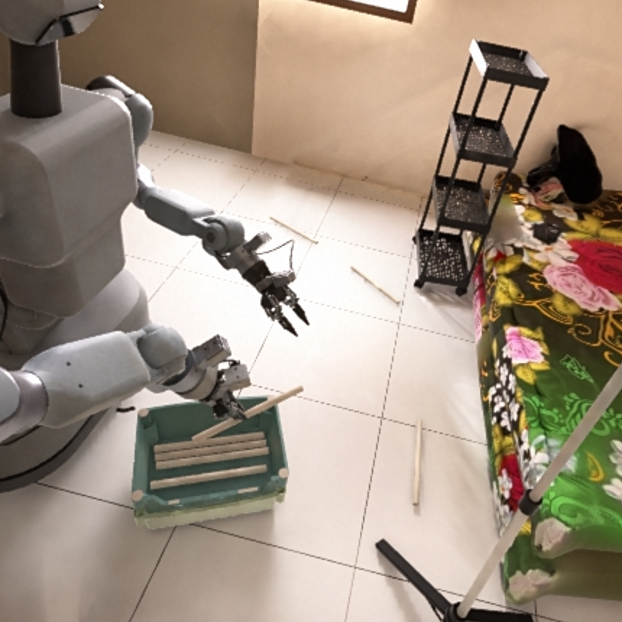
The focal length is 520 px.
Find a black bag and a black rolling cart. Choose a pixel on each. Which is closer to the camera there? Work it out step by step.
Black bag: pixel (577, 165), depth ≈ 220.3 cm
Black rolling cart: pixel (491, 156), depth ≈ 162.6 cm
Comparison: 162.6 < 220.3
Closer to the camera: black rolling cart
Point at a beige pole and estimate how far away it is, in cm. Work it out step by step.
Pixel: (206, 478)
Edges: (150, 485), (265, 468)
Size in the image = √((265 - 150)² + (485 - 468)²) = 116 px
Real size ≈ 24.6 cm
Distance = focal length × real size / size in the image = 520 × 24.6 / 116 = 110.3 cm
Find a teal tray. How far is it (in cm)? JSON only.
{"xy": [152, 433], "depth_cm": 118.5}
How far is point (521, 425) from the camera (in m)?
1.273
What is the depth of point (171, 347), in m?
0.851
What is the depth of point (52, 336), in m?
1.151
